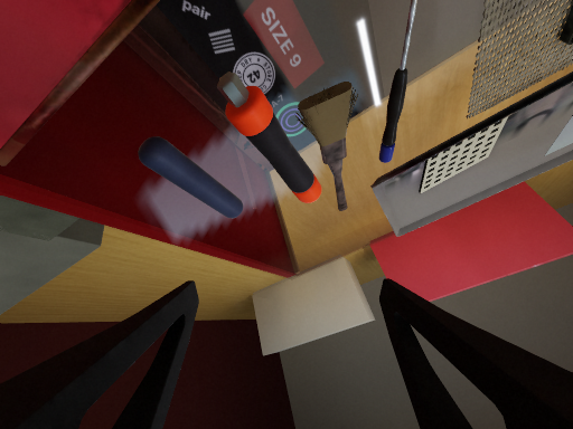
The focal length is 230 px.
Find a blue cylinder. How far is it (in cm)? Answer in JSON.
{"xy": [159, 162], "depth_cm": 16.0}
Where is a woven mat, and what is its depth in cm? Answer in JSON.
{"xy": [554, 6], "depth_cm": 16.4}
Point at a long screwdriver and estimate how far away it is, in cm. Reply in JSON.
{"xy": [393, 115], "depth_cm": 19.7}
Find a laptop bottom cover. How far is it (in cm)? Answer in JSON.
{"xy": [547, 127], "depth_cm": 29.4}
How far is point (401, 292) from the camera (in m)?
0.092
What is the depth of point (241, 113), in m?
0.143
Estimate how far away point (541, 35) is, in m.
0.181
